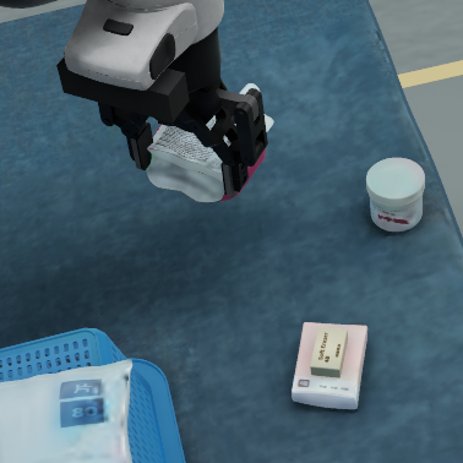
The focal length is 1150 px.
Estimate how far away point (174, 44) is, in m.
0.787
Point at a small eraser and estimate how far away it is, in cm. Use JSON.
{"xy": [325, 346], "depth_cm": 95.2}
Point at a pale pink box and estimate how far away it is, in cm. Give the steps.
Position in the image: (349, 376)
Opposite edges: (297, 359), (362, 369)
Size in the image = sqrt((362 - 297)**2 + (369 - 359)**2) = 66 px
Actual size ~ 5.5 cm
Distance from the camera = focal length * actual size / size in the image = 1150 * 5.5 / 66 = 95.8 cm
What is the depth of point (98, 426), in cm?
81.5
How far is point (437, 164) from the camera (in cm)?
215.8
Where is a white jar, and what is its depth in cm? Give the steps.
Position in the image: (399, 214)
Opposite edges: (371, 213), (422, 212)
Size in the image = sqrt((422 - 371)**2 + (213 - 212)**2) = 51 px
Actual size ~ 4.7 cm
Distance from the camera = focal length * actual size / size in the image = 1150 * 4.7 / 51 = 106.0 cm
